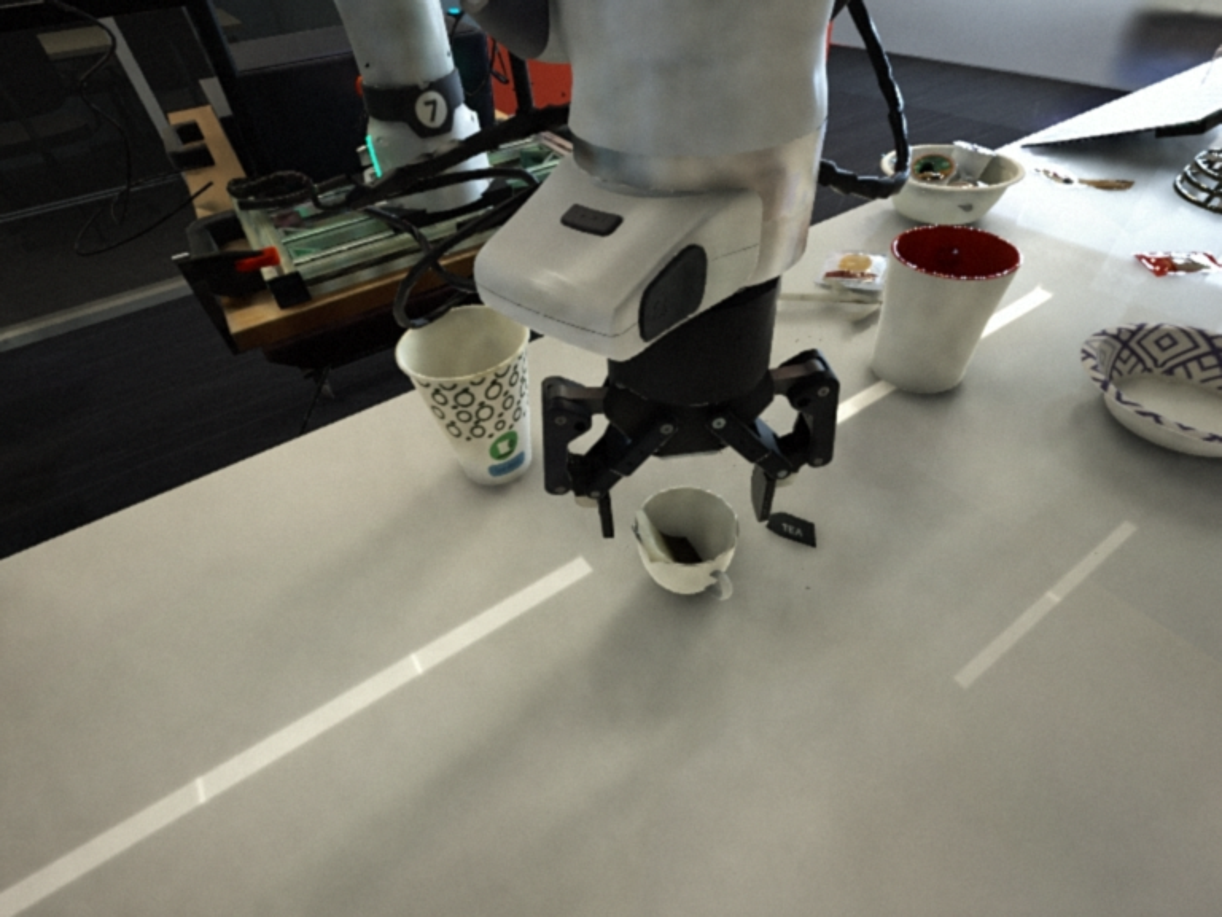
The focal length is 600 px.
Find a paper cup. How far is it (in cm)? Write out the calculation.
Location: (492, 416)
Opposite edges: (436, 421), (526, 363)
Size in pixels = √((526 - 436)² + (421 - 363)²) = 107 px
Real size ≈ 7.4 cm
Depth = focal length × real size / size in pixels = 600 × 7.4 / 107 = 41.5 cm
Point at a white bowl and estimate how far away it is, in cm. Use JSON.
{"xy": [915, 199], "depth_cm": 69.9}
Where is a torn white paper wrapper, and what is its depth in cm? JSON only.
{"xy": [845, 295], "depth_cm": 59.0}
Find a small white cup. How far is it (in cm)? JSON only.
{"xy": [680, 511], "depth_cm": 38.6}
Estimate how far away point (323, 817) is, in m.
0.301
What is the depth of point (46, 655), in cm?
37.8
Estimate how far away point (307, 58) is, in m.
0.827
